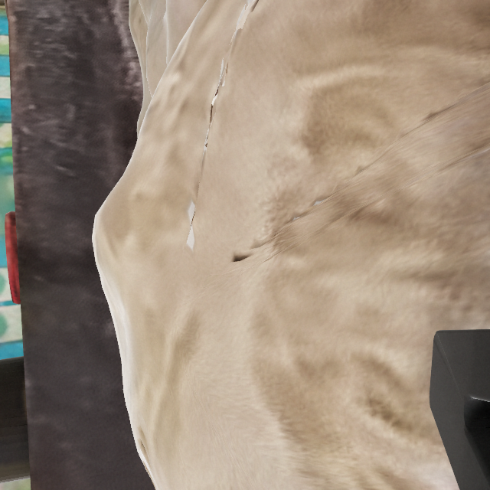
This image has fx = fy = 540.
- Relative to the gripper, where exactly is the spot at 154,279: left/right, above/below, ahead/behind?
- 0.013 m to the left / 0.003 m up / 0.051 m forward
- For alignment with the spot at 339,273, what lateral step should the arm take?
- 0.032 m to the right
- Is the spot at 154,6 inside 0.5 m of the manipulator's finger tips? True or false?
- True
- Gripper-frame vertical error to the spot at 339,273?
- 0.013 m up
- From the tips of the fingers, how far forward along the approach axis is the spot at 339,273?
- Approx. 0.021 m
